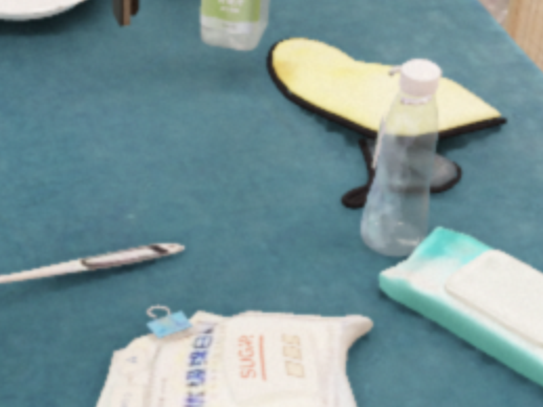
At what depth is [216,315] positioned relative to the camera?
107.6cm

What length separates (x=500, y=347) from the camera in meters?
1.07

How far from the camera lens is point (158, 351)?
1.04m

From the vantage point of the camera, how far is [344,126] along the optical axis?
1.31 metres

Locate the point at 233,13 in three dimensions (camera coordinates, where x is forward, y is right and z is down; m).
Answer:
(1.308, -0.037, -0.185)

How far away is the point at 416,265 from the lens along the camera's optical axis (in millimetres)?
1133

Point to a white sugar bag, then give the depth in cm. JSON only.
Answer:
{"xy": [267, 389], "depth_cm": 100.0}

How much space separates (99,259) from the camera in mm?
1127

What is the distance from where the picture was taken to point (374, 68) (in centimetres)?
137.5

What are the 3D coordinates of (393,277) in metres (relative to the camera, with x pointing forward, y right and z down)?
(1.122, 0.103, 0.063)

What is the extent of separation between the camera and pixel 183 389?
100.9 cm
